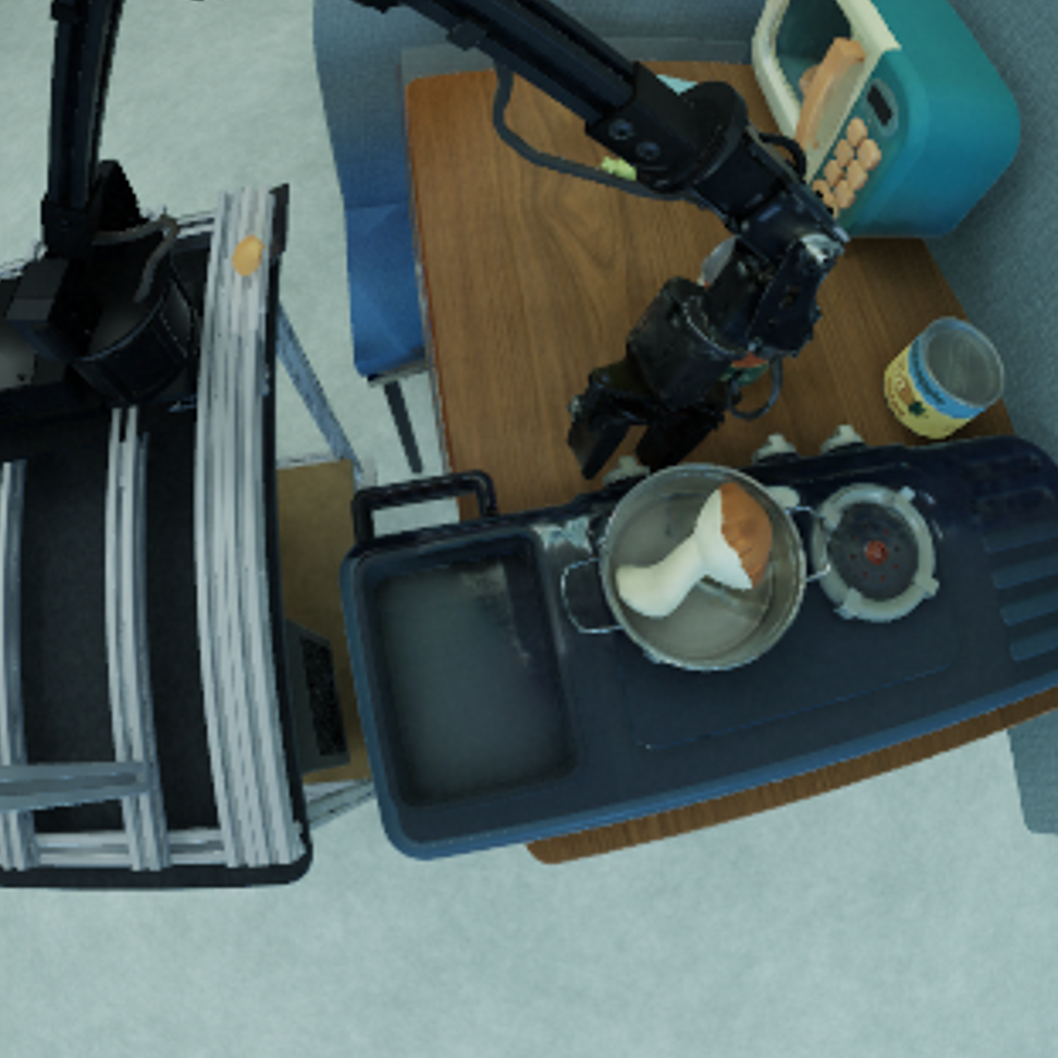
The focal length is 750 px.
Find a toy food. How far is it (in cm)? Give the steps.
Position in the image: (736, 546)
Endpoints: (643, 614), (764, 513)
Size in pixels = sqrt((764 - 643)^2 + (614 - 513)^2) = 158 px
Physical size: about 7.4 cm
Depth = focal length * physical size / size in pixels = 750 * 7.4 / 158 = 35.1 cm
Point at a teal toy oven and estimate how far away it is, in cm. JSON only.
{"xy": [903, 107], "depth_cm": 38.5}
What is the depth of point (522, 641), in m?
0.401
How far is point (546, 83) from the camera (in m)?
0.212
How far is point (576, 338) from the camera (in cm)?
46.6
